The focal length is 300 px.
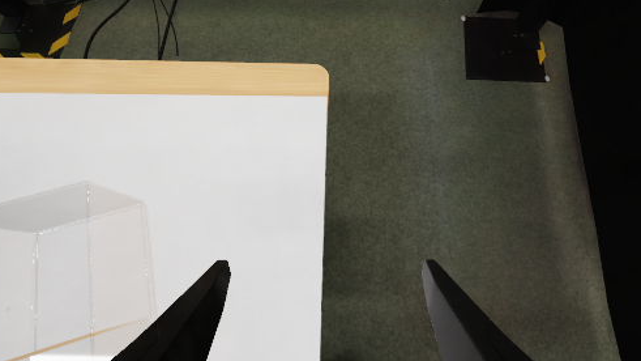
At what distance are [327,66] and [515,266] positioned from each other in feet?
3.47

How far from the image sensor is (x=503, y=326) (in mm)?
989

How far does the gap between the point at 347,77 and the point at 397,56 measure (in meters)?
0.24

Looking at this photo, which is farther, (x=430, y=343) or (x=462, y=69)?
(x=462, y=69)

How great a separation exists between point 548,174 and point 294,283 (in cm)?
116.1

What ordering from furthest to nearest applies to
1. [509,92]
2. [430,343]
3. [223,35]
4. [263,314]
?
[223,35]
[509,92]
[430,343]
[263,314]

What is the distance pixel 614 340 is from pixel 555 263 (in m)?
0.27

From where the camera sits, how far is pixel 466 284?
3.380ft

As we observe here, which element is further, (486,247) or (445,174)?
(445,174)

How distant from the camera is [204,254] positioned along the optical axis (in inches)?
16.66

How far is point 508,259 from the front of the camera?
1043 mm

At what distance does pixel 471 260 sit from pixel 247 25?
1.35m

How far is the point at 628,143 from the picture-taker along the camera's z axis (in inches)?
35.36

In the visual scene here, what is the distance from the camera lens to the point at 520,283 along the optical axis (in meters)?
1.02

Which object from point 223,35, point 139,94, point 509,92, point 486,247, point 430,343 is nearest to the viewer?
point 139,94

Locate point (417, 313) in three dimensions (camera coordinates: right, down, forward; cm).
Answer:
(32.5, 43.8, 101.6)

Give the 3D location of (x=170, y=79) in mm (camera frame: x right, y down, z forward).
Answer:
(-255, -175, 528)

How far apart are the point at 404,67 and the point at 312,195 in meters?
1.05

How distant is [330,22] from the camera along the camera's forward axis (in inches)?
53.71

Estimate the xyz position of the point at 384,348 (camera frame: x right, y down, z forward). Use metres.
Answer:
(0.210, 0.537, 0.995)

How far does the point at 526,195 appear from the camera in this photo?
109.9 centimetres

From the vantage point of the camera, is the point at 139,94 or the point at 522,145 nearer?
the point at 139,94

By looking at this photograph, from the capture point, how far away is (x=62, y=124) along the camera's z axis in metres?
0.49
